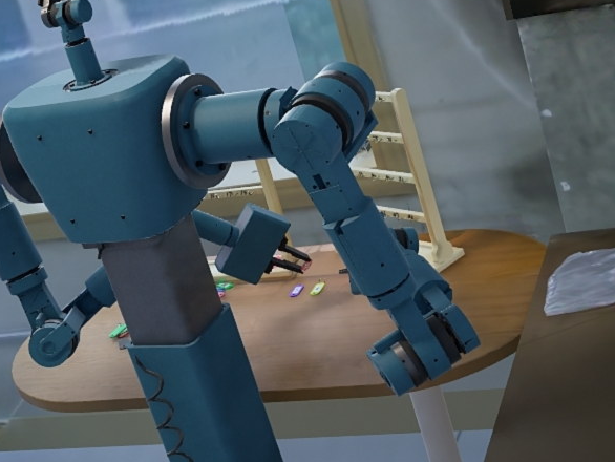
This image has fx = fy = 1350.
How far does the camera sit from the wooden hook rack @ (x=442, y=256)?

9.0 ft.

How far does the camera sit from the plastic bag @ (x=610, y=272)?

7.8 ft.

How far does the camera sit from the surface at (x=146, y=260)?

7.1 ft.

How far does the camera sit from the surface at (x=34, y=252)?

7.9 ft.

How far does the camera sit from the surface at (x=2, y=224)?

7.8 ft.

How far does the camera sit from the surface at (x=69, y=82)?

7.0 ft.

